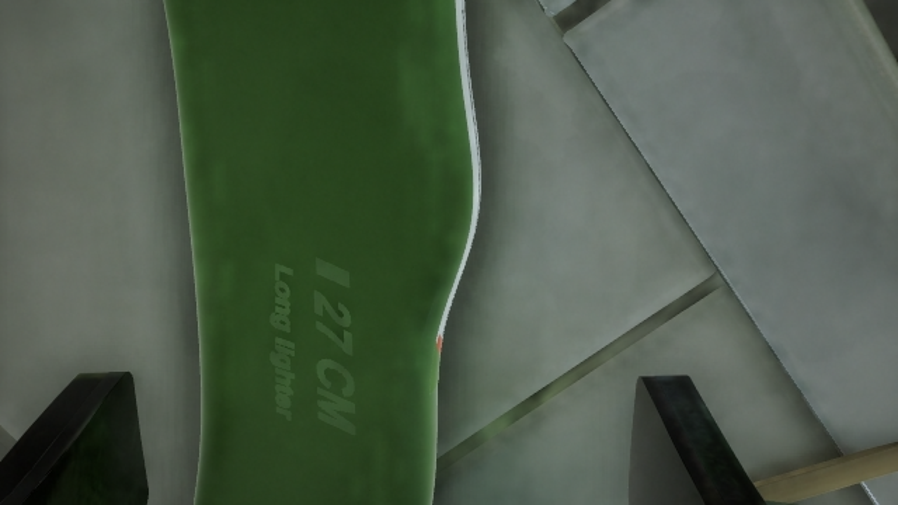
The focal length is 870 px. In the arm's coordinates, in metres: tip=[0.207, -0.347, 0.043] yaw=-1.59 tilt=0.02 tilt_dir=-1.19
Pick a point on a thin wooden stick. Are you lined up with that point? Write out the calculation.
Thin wooden stick: at (872, 466)
Spot straight below the gripper: (395, 365)
Offset right in the image: about 0.081 m
Offset up in the image: about -0.019 m
Image right, in the arm's axes = (cos(yaw), sin(yaw)) = (cos(-1.59), sin(-1.59)) = (-0.019, -1.000)
Image up, in the arm's axes = (-sin(yaw), cos(yaw)) = (1.000, -0.019)
Move = offset right * image right + offset up * image up = 0.081 * (-0.019, -1.000) + (-0.019) * (1.000, -0.019) = (-0.021, -0.081) m
Target = tip + move = (0.207, -0.347) + (-0.021, -0.081) = (0.186, -0.428) m
Length of the move = sqrt((-0.021)^2 + (-0.081)^2) = 0.084 m
Lined up (within 0.02 m)? 0.084 >= 0.02, so no
